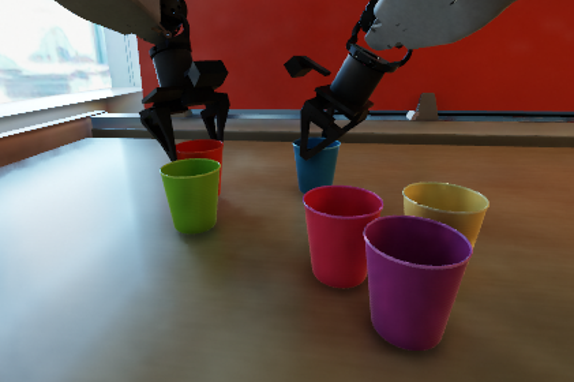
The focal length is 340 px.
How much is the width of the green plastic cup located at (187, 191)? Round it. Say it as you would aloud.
six centimetres
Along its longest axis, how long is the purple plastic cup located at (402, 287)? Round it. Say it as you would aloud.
ten centimetres
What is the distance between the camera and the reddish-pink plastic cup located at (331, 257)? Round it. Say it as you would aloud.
thirty-one centimetres
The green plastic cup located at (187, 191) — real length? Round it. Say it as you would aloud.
ten centimetres
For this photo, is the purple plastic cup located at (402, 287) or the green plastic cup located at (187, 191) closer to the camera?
the purple plastic cup
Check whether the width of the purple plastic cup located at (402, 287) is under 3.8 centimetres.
nope
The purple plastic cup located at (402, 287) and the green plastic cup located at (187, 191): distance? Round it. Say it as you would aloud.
twenty-six centimetres
